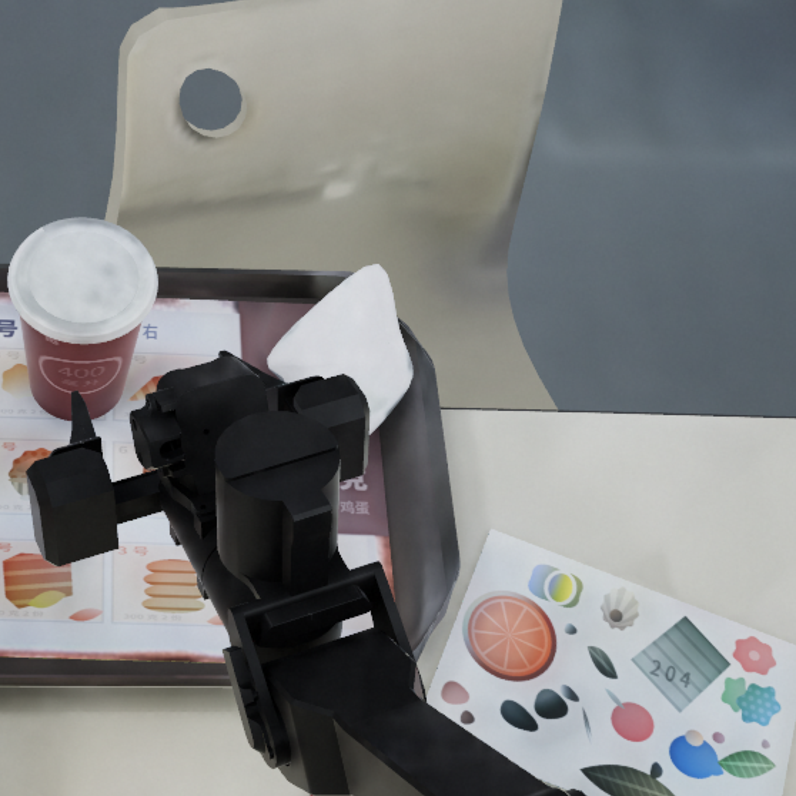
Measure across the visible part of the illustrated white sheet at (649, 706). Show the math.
Actual size ≈ 21.2 cm
Endpoints: (451, 631), (788, 760)
Size in the image = √((788 - 451)² + (760 - 631)²) = 361 px
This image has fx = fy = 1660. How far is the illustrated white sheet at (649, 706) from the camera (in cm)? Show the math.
Distance from the camera = focal length × actual size / size in the image = 1660 × 21.2 / 361 = 97.5 cm
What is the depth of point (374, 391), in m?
1.074
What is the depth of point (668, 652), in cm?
102.5
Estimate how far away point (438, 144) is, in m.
1.316
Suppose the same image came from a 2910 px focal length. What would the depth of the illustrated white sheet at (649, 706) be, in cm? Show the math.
Distance from the camera = focal length × actual size / size in the image = 2910 × 21.2 / 361 = 170.9 cm
